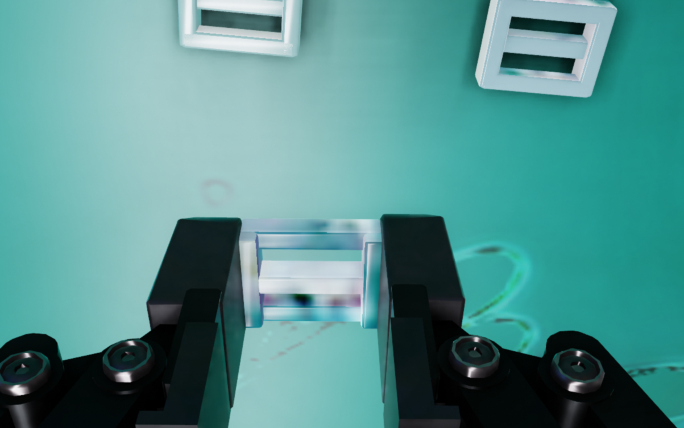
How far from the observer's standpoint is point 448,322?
0.081 m

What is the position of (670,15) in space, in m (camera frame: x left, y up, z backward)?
(-0.056, 0.034, -0.122)

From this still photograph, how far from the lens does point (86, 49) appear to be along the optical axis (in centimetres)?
12.5

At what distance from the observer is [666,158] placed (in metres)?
0.137

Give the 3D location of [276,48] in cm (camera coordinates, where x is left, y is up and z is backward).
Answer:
(1.1, 2.7, -11.9)

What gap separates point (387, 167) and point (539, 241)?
0.120ft

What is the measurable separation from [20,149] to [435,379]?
101mm

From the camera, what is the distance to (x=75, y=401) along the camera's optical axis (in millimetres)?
67

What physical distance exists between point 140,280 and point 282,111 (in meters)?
0.052

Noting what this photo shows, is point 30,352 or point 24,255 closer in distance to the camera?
point 30,352

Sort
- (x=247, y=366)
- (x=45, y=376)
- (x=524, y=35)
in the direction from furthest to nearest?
(x=247, y=366), (x=524, y=35), (x=45, y=376)

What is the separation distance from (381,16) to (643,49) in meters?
0.046

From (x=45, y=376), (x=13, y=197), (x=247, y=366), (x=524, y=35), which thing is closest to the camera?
(x=45, y=376)

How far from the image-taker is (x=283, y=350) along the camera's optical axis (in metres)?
0.166

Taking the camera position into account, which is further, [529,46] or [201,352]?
[529,46]

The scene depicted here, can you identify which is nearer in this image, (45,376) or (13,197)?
(45,376)

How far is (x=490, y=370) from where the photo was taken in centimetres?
6.9

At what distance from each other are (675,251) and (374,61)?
7.6 centimetres

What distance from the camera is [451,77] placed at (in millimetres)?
128

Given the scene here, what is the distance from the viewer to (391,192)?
0.142 meters

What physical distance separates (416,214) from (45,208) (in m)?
0.085

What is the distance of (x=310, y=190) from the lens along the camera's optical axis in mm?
141

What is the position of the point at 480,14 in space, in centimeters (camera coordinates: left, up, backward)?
(-2.4, 3.4, -12.2)
